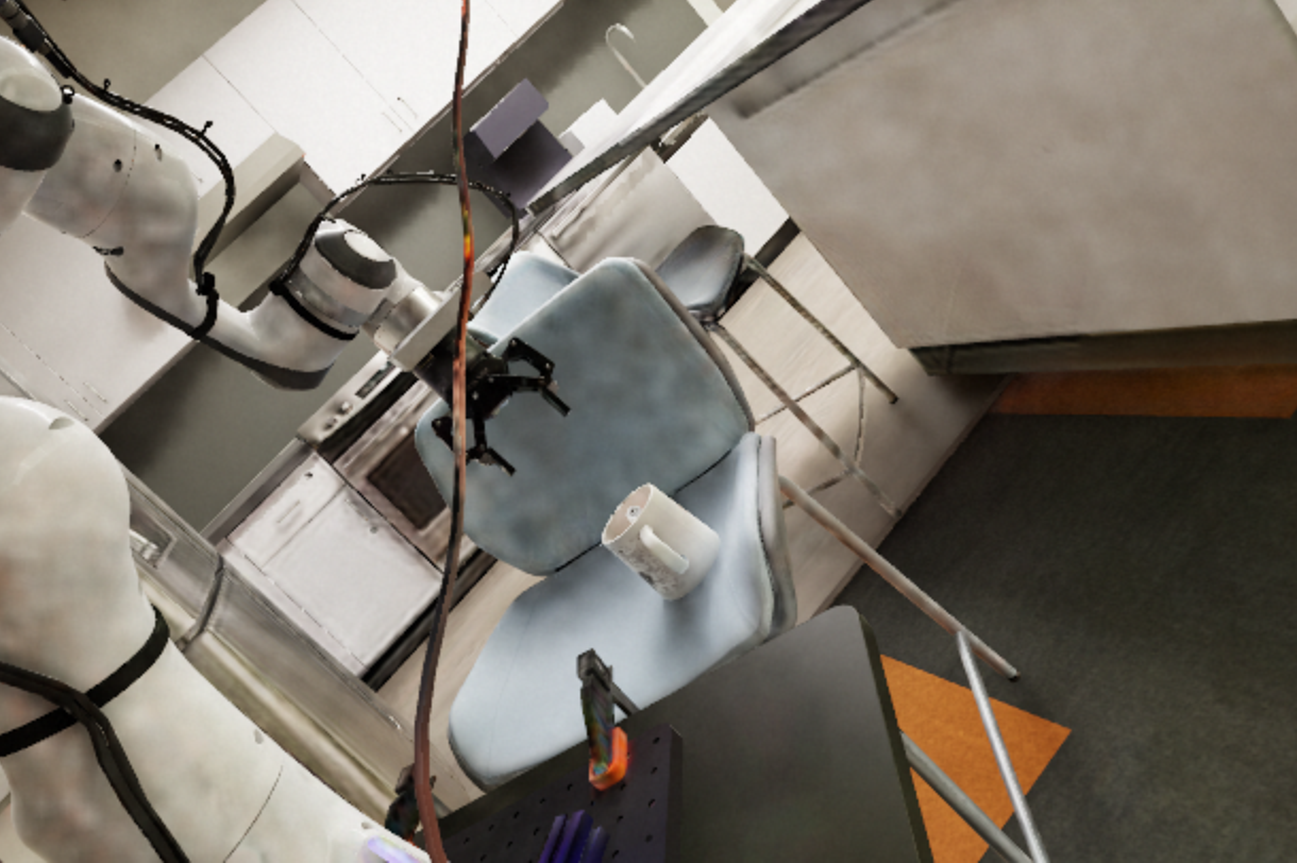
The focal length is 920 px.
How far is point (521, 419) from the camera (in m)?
1.363
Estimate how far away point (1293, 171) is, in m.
1.240
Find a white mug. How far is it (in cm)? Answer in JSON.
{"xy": [689, 553], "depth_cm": 102.6}
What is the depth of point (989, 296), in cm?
187.8
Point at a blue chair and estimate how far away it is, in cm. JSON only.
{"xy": [704, 273], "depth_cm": 205.9}
